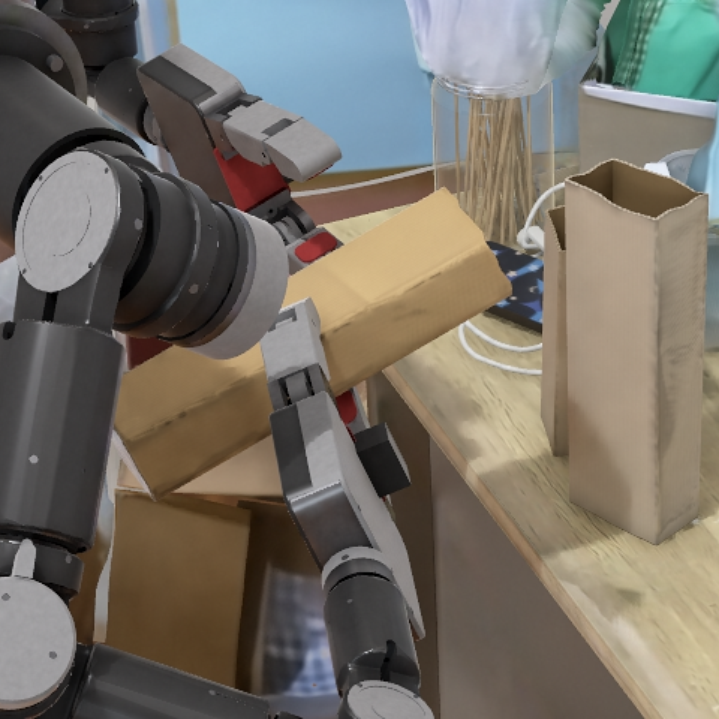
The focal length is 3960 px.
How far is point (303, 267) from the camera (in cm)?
292.9
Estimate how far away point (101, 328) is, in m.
2.361
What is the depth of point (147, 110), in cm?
308.1
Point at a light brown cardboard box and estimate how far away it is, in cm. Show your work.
Pixel: (634, 424)
Edge pixels: (636, 166), (636, 535)
Size in pixels = 535 - 166 = 369 px
Actual size ~ 28.2 cm
Depth = focal length * actual size / size in pixels = 3960 * 28.2 / 369 = 302.6 cm
